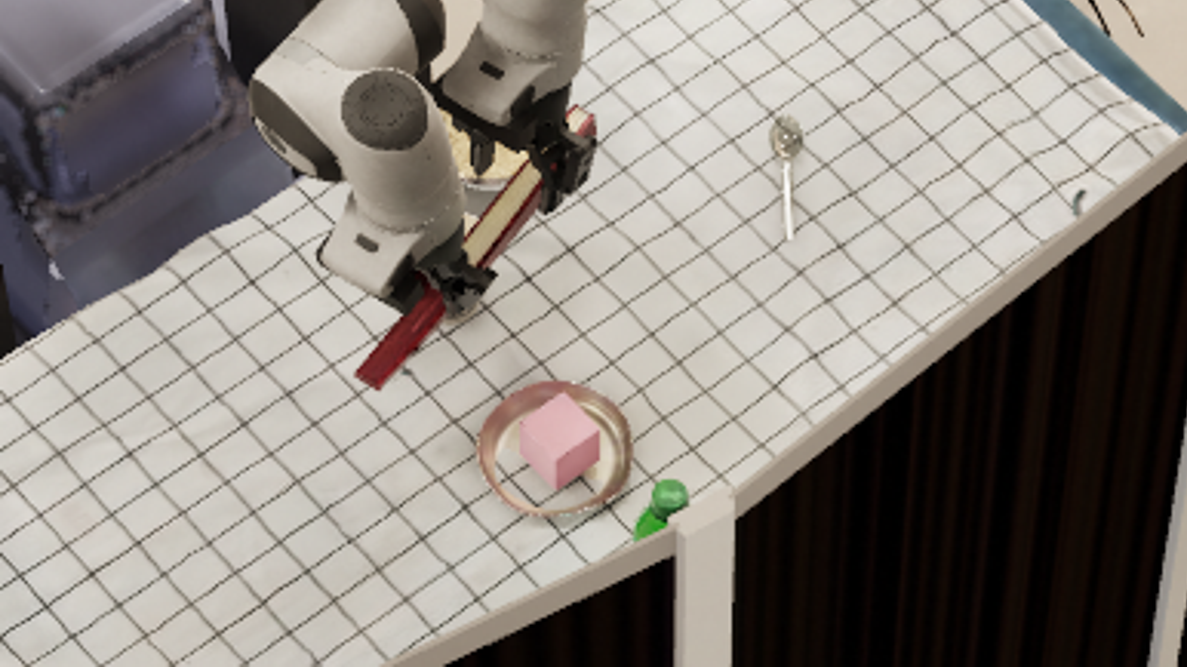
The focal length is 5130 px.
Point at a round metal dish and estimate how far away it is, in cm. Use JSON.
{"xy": [613, 484], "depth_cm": 442.3}
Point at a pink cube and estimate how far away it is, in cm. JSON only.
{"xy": [561, 438], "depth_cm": 439.2}
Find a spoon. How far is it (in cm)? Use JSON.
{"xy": [785, 136], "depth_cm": 463.9}
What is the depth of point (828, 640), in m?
3.503
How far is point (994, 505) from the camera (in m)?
3.571
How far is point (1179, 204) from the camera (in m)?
3.457
